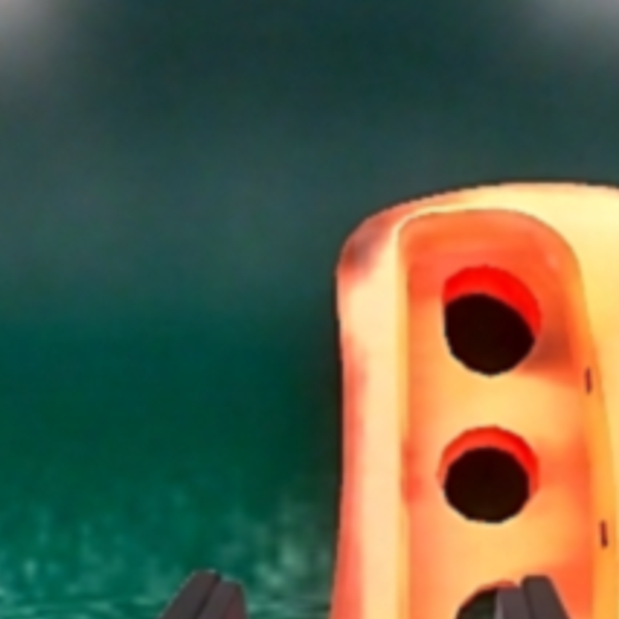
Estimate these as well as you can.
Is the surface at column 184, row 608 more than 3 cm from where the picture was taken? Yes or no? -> yes
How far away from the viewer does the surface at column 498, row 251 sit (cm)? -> Approximately 15.2 cm.
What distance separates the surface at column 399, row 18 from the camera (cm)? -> Estimated at 23.2 cm.
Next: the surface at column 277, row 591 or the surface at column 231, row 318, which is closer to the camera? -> The nearer one is the surface at column 277, row 591.
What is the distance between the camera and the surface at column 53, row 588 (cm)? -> Its depth is about 12.7 cm.
